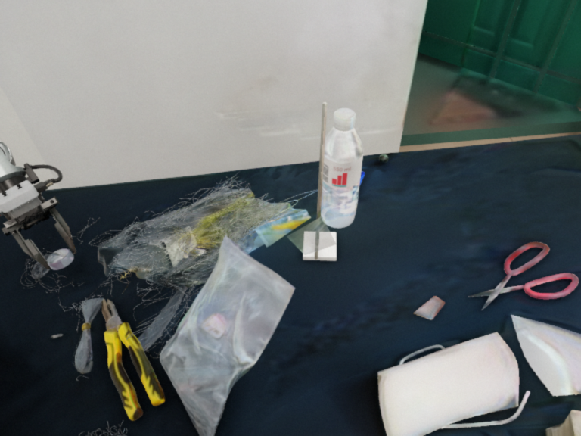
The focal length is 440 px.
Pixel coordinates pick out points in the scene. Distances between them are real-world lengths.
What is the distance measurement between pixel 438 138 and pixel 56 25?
1649 mm

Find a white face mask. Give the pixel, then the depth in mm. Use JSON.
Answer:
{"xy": [481, 382], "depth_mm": 562}

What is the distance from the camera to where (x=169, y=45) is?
1523 mm

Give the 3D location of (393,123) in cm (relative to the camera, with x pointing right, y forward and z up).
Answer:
(43.9, 185.1, 40.4)

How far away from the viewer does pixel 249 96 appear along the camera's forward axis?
1.70 metres

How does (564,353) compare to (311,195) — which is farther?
(311,195)

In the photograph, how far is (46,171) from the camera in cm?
188.5

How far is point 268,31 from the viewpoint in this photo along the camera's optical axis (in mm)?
1517

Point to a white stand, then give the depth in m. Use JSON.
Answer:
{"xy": [313, 241], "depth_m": 0.605}

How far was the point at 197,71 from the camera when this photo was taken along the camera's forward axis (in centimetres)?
160.5

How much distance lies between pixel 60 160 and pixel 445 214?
1659 mm

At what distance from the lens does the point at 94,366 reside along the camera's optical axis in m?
0.62

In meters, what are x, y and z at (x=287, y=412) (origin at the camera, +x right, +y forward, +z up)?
(-0.003, 0.570, -0.254)

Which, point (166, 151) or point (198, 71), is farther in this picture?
point (166, 151)

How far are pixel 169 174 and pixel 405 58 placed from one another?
3.630ft

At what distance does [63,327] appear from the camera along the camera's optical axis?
66.4 centimetres

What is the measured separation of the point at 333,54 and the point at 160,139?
78.4cm

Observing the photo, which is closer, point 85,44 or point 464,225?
point 464,225

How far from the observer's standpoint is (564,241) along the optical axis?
2.439ft

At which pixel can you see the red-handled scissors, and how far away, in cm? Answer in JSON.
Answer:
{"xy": [499, 287], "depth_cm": 67.9}
